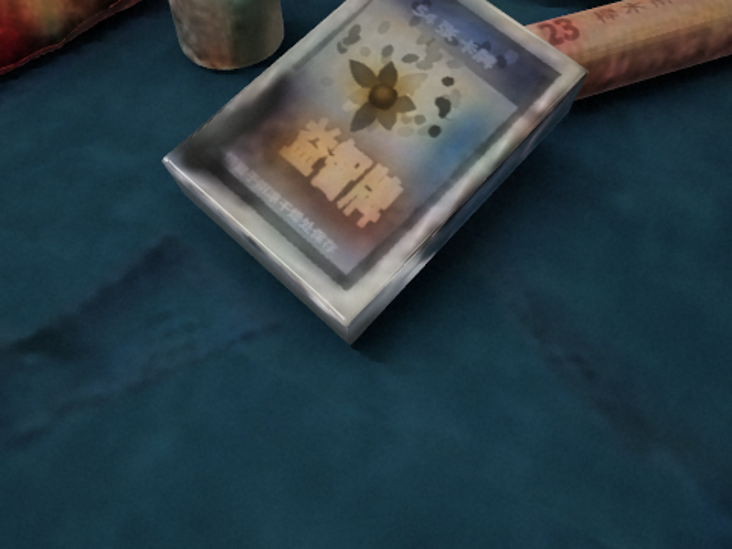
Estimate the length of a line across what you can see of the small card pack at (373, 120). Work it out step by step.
Real size ≈ 6.2 cm
Opposite edges: (293, 45), (472, 213)
Apparent size = sqrt((472 - 293)^2 + (213 - 45)^2) = 245 px
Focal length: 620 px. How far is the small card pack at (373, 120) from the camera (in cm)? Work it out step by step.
Depth = focal length * real size / apparent size = 620 * 6.2 / 245 = 15.7 cm
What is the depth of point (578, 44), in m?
0.188
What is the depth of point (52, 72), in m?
0.229
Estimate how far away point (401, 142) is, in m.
0.149
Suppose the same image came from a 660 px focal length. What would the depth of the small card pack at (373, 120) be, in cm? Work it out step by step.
Depth = focal length * real size / apparent size = 660 * 6.2 / 245 = 16.7 cm
